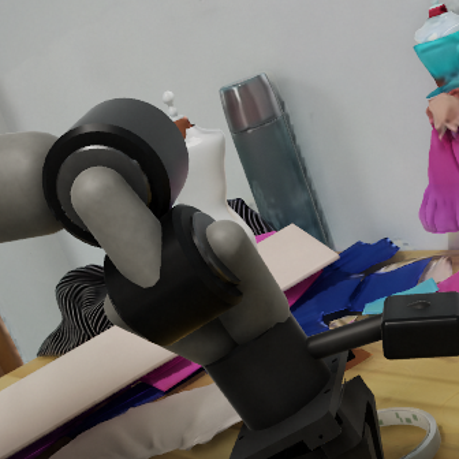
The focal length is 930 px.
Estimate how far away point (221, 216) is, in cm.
64.3
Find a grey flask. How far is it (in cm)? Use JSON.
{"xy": [272, 155], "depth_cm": 107.3}
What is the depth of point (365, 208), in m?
1.078
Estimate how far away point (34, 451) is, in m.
0.856
